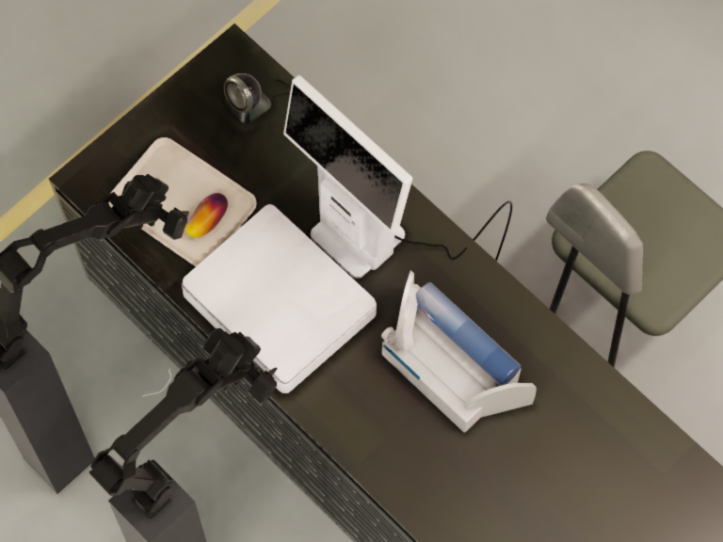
From this vantage point, how far off is the white checkout terminal near (356, 188) in cm? Round it. Don't use digits. Answer: Four hundred eighteen centimetres
Distance of the black barcode scanner near (242, 100) relative to the mango near (207, 209) in cm? Round it. Don't use digits. Answer: Twenty-nine centimetres
how far away is the surface at (302, 111) from the camera in this shot
(in cm) Round it. Don't use digits. Answer: Four hundred fifteen centimetres
Work out how far the grey chair near (658, 257) is from the camera's viewpoint. (in cm) Round it. Don't use digits. Answer: Five hundred centimetres
Would you say the black barcode scanner near (242, 100) or the surface at (426, 147) is farther from the camera? Answer: The surface at (426, 147)
Along the viewing direction, how far away is the white scale near (303, 297) in cm? Round it. Don't use digits. Answer: Four hundred forty-seven centimetres
Work out which of the mango near (207, 209) and the surface at (125, 431) is closer to the camera. Answer: The mango near (207, 209)
